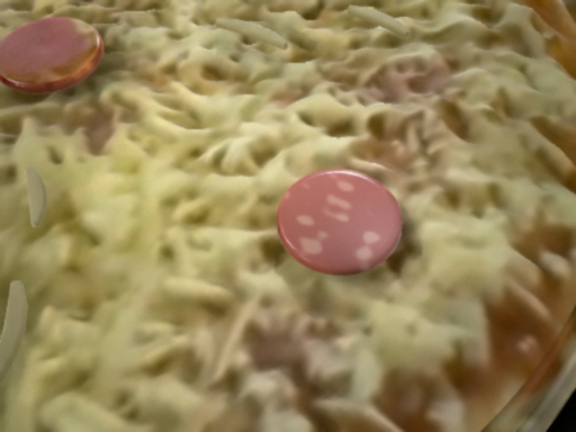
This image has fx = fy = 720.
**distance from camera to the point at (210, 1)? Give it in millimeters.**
about 248 mm

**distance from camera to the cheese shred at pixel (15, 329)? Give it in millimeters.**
about 163 mm

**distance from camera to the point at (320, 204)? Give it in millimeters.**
about 179 mm

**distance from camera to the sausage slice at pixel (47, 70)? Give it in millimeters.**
about 218 mm

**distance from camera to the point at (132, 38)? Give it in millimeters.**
about 236 mm

